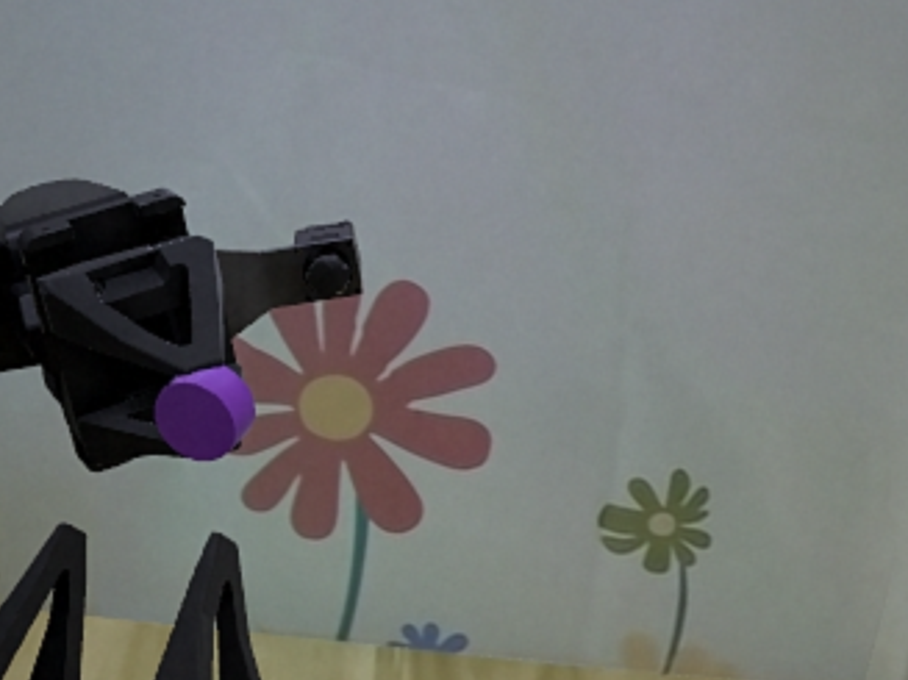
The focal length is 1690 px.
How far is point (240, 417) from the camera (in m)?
0.58
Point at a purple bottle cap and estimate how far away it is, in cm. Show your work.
Pixel: (198, 434)
Endpoints: (170, 446), (240, 377)
Size in pixels = √((240 − 170)² + (446 − 377)²) = 98 px
Physical size ≈ 3.5 cm
Distance = focal length × physical size ÷ size in pixels = 1690 × 3.5 ÷ 98 = 60.4 cm
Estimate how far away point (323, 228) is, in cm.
70.6
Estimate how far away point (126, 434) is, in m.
0.63
